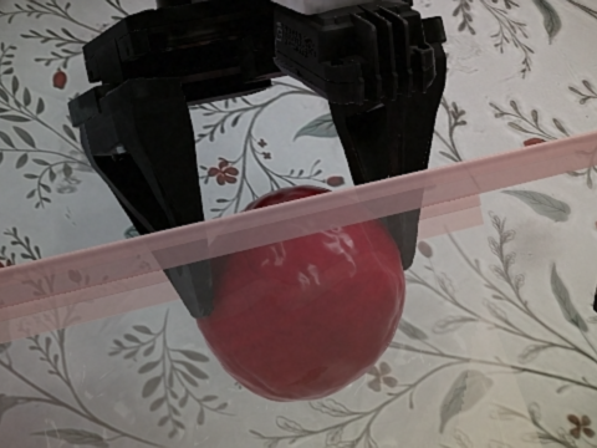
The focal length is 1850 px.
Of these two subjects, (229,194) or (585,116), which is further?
(585,116)

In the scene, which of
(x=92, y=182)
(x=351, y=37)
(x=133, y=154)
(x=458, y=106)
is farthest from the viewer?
(x=458, y=106)

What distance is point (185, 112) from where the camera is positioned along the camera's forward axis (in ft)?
1.958

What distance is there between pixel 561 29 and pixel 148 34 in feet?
1.104

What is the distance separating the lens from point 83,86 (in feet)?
2.676

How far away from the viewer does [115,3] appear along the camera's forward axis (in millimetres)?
845

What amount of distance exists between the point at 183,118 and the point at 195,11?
3.6 cm

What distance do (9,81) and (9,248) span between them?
3.37 inches

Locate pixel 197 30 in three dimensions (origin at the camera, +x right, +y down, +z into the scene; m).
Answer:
(-0.033, -0.063, 0.607)

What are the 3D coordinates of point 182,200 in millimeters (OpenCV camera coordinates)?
(-38, -8, 606)

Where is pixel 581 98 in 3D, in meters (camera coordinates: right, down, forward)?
(0.134, -0.059, 0.876)

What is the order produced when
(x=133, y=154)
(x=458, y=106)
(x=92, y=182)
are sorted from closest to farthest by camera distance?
1. (x=133, y=154)
2. (x=92, y=182)
3. (x=458, y=106)

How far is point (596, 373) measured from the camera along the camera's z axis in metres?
0.793

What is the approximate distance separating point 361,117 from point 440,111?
0.600 feet

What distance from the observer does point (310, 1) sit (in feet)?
1.799

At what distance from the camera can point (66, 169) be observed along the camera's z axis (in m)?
0.790

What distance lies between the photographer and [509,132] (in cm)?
85.5

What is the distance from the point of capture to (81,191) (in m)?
0.786

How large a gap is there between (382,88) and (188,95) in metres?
0.120

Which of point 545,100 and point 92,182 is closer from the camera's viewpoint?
point 92,182

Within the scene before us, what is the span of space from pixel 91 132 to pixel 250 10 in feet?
0.231

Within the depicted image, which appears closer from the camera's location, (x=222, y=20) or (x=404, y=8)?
(x=404, y=8)

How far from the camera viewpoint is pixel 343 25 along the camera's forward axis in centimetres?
54.5
